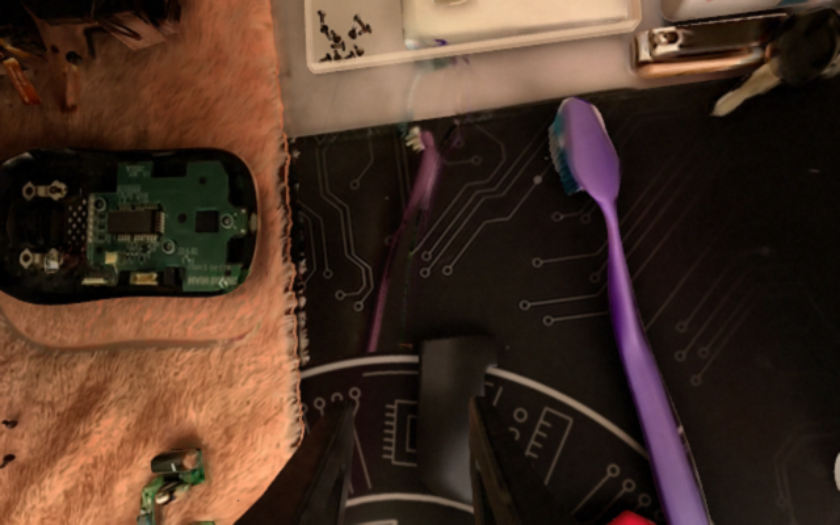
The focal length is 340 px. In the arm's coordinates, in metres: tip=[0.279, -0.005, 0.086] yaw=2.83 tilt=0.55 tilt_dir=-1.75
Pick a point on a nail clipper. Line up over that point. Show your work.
Nail clipper: pixel (676, 54)
Going straight down, the gripper lands at: (418, 382)
Offset right in the image ≈ 0.090 m
Offset up in the image ≈ 0.115 m
Image right, in the arm's axes = (cos(yaw), sin(yaw)) = (cos(2.83), sin(2.83)) = (-0.952, 0.307)
Image up, in the arm's axes = (-sin(yaw), cos(yaw)) = (-0.307, -0.952)
Move = offset right * image right + offset up * image up = 0.090 * (-0.952, 0.307) + 0.115 * (-0.307, -0.952) = (-0.121, -0.082) m
Goal = tip + move = (0.279, -0.005) + (-0.121, -0.082) = (0.158, -0.087) m
Distance to move = sqrt((-0.121)^2 + (-0.082)^2) = 0.146 m
Lined up to begin with (within 0.02 m)? 0.146 >= 0.02, so no
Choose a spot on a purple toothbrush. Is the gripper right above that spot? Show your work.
Purple toothbrush: pixel (576, 154)
Going straight down, the gripper lands at: (418, 382)
Offset right in the image ≈ 0.052 m
Offset up in the image ≈ 0.077 m
Image right, in the arm's axes = (cos(yaw), sin(yaw)) = (cos(2.83), sin(2.83)) = (-0.952, 0.307)
Image up, in the arm's axes = (-sin(yaw), cos(yaw)) = (-0.307, -0.952)
Move = offset right * image right + offset up * image up = 0.052 * (-0.952, 0.307) + 0.077 * (-0.307, -0.952) = (-0.073, -0.057) m
Goal = tip + move = (0.279, -0.005) + (-0.073, -0.057) = (0.206, -0.062) m
Distance to move = sqrt((-0.073)^2 + (-0.057)^2) = 0.093 m
Lined up (within 0.02 m)? 0.093 >= 0.02, so no
